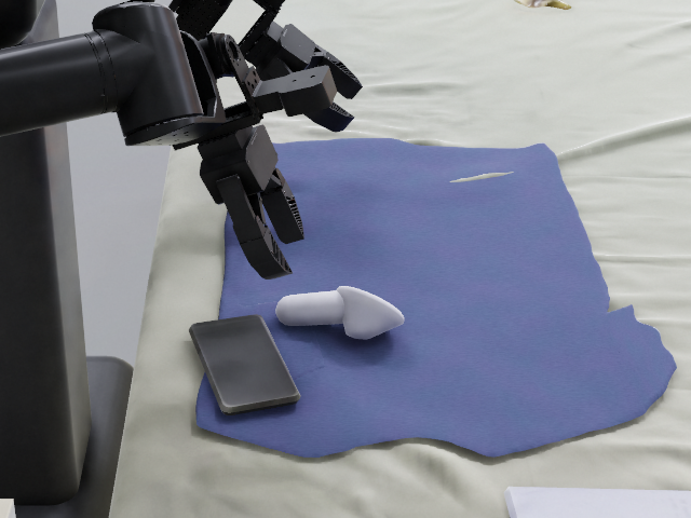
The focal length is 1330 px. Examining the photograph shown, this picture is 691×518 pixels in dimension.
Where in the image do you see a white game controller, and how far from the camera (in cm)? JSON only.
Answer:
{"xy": [346, 310], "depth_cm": 141.6}

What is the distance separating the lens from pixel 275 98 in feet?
4.27

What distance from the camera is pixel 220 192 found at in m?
1.32

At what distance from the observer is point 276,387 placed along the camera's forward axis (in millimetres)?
1332

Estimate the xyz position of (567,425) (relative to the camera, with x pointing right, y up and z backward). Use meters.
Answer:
(0.220, -0.165, -1.318)

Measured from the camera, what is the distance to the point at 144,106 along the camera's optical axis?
119.5cm

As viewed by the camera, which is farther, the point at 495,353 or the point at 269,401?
the point at 495,353

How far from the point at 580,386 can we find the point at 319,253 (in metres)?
0.37

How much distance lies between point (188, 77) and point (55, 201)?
25.3 cm

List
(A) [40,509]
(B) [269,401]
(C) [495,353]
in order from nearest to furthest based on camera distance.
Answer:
(B) [269,401], (C) [495,353], (A) [40,509]

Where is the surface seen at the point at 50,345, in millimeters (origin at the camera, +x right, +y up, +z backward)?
(-317, -93, -1428)

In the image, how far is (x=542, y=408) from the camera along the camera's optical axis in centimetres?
134.1

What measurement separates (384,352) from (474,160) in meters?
0.47

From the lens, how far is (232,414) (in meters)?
1.31

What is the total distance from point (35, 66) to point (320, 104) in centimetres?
27.9

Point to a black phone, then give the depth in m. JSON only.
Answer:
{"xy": [231, 375], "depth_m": 1.348}

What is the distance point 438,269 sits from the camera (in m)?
1.56

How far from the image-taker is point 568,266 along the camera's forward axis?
5.159 feet

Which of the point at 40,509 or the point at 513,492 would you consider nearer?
the point at 513,492
